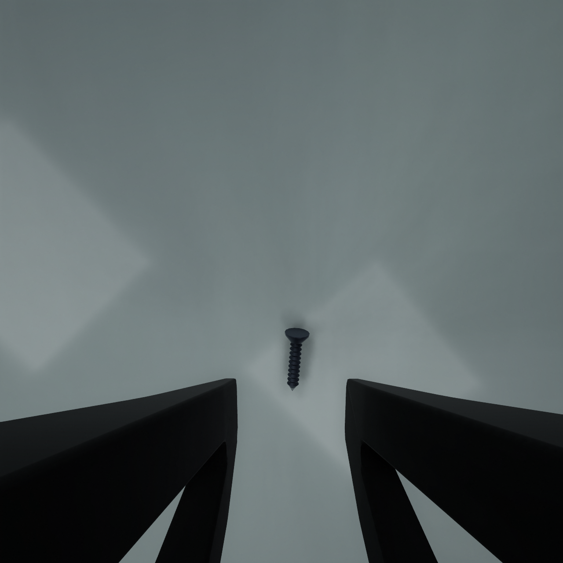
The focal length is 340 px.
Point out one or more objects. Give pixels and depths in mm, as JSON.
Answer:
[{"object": "loose screw", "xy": [296, 337], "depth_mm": 95}]

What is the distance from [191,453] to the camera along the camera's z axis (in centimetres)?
4.1

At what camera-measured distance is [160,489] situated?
0.032m

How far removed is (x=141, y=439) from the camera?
28mm

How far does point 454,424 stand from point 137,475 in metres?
0.028

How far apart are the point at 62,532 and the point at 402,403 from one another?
0.119 feet

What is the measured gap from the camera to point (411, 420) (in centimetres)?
4.0

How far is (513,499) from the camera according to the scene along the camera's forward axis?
0.94 inches

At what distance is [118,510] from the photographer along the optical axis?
0.025 meters

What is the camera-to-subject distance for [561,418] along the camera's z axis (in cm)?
2.9

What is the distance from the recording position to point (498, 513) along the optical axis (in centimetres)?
2.6

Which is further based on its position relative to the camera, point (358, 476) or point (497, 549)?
point (358, 476)

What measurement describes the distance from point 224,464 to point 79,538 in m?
0.045

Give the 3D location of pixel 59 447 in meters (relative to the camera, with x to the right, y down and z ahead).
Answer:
(-0.013, 0.010, 0.020)

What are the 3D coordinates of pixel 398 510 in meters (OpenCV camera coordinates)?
(0.019, 0.037, 0.055)

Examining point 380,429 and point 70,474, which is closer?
point 70,474

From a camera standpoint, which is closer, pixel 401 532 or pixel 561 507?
pixel 561 507
